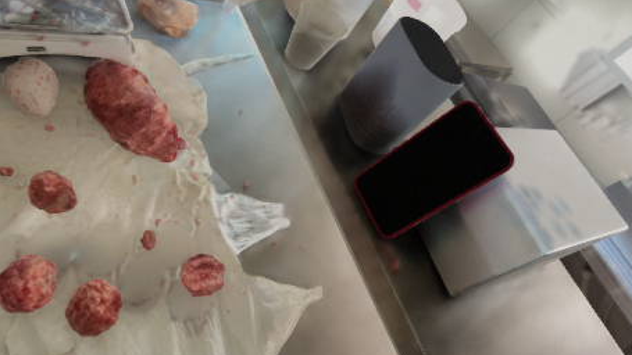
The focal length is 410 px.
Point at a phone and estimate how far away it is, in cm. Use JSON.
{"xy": [452, 153], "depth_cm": 40.8}
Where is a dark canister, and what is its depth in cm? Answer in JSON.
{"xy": [404, 57], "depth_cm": 43.8}
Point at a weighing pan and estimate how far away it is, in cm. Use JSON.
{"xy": [90, 13], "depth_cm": 83.6}
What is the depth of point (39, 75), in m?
0.771
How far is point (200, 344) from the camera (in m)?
0.685
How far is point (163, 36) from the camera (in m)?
1.070
